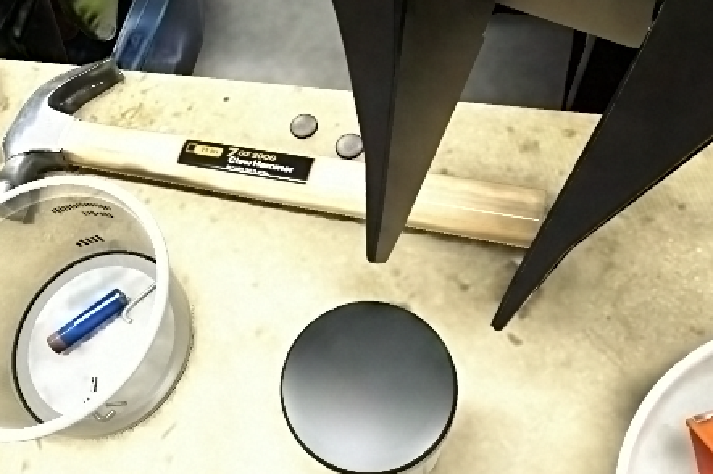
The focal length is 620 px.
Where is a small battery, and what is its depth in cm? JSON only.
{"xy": [100, 313], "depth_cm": 30.8}
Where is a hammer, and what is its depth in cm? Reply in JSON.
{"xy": [29, 141], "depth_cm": 34.6}
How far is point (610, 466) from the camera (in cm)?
24.6
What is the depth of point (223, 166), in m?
0.313
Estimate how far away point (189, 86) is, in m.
0.365
